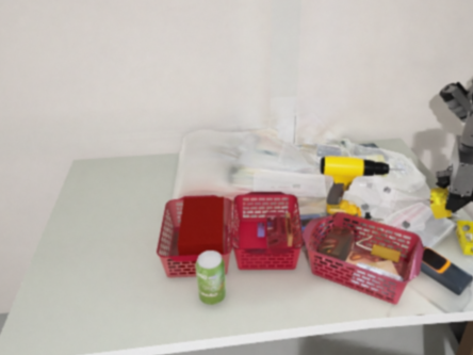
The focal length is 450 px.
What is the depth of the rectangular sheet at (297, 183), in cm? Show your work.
Real size ~ 21.9 cm
Edge pixels: (253, 180), (325, 186)
Size in the image = sqrt((325 - 253)**2 + (186 - 180)**2) = 72 px
Distance = focal length * real size / size in the image = 450 * 21.9 / 72 = 136.9 cm
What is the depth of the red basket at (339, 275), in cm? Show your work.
Real size ~ 28.9 cm
Edge pixels: (302, 234), (419, 273)
Size in the image = sqrt((419 - 302)**2 + (273 - 234)**2) = 123 px
Distance = focal length * real size / size in the image = 450 * 28.9 / 123 = 105.7 cm
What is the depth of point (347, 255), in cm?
116.9
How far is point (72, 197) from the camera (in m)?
1.412
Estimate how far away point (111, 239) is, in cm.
125.0
